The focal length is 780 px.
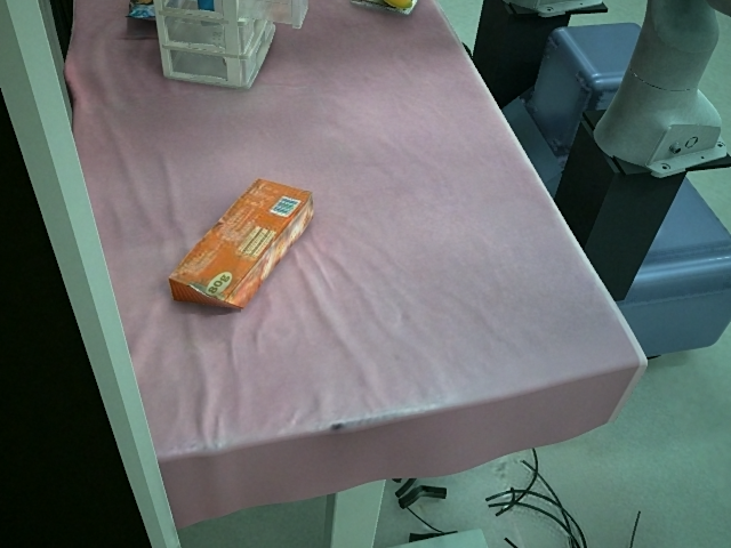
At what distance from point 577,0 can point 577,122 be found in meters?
0.309

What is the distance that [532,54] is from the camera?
1676mm

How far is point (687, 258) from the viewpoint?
1645 millimetres

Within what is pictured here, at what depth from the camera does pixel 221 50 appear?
1292 millimetres

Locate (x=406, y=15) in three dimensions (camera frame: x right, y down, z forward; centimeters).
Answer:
(8.1, -51.4, 154.1)

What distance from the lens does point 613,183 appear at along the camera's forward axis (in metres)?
1.285

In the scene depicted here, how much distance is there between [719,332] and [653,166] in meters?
0.704

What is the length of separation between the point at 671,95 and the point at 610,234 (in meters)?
0.285

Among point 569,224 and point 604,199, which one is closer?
point 604,199

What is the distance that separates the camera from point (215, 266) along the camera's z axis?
1002mm

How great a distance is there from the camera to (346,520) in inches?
49.79

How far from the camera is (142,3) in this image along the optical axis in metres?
1.458

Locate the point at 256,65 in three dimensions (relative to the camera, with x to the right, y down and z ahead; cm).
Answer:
(-19.5, -37.2, 138.3)

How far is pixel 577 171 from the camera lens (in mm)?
1389

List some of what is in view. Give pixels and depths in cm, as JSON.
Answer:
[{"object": "orange box", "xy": [287, 212], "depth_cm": 107.3}]

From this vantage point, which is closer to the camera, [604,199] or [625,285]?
[604,199]

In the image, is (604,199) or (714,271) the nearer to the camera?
(604,199)

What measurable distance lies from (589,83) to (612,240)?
0.965 feet
